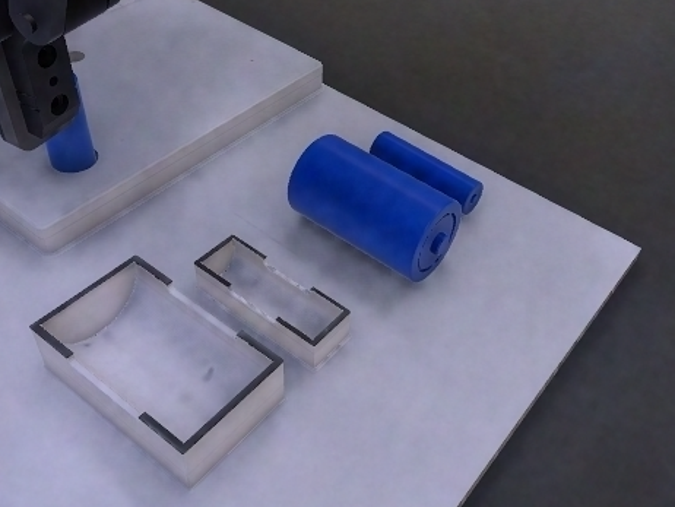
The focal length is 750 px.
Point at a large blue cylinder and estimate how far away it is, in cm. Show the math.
Position in the image: (402, 240)
Endpoints: (295, 163), (448, 248)
Size in pixels = sqrt((448 - 295)**2 + (248 - 163)**2) = 175 px
Actual size ~ 6.4 cm
Distance = focal length * actual size / size in pixels = 750 * 6.4 / 175 = 27.4 cm
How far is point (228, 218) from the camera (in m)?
0.292
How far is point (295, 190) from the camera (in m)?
0.277
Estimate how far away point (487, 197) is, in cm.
31.7
